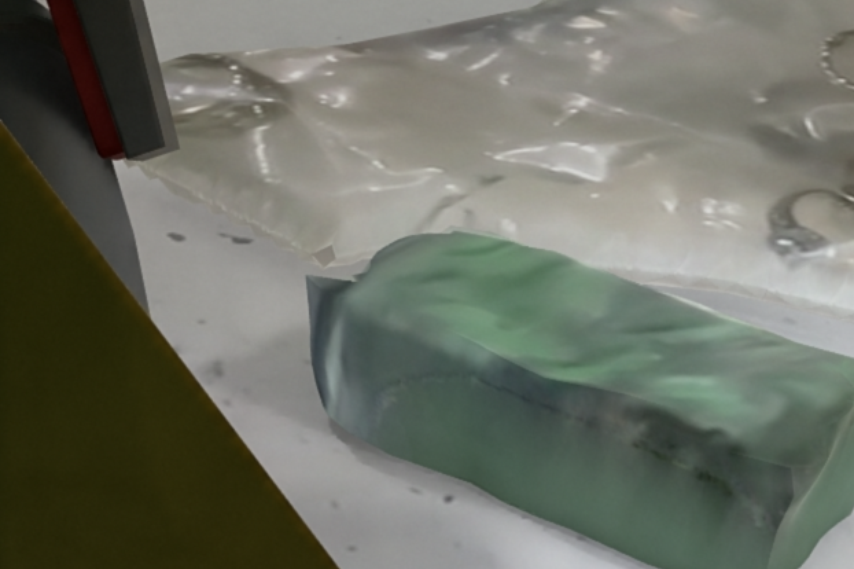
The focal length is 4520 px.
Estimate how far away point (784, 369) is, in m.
0.577
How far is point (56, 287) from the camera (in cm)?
21.6
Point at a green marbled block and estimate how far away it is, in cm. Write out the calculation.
Pixel: (621, 450)
Opposite edges: (537, 516), (620, 277)
Apparent size = sqrt((620 - 537)^2 + (516 - 277)^2) = 253 px
True size: about 3.4 cm
Depth = focal length * true size / apparent size = 4520 * 3.4 / 253 = 60.7 cm
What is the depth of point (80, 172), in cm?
51.6
